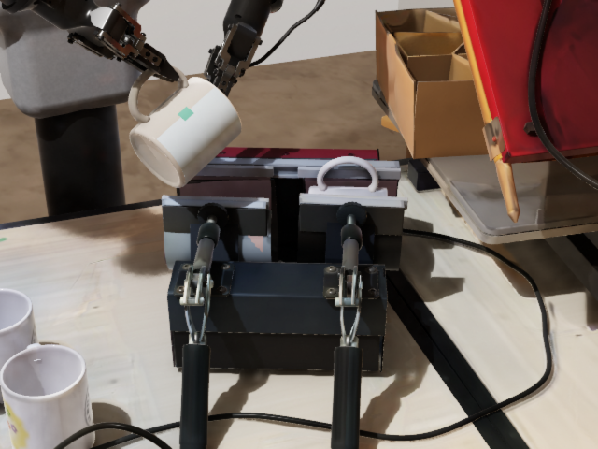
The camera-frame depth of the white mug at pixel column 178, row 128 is 111 centimetres.
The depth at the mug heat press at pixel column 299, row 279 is 113 centimetres.
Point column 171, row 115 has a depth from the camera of 111 centimetres.
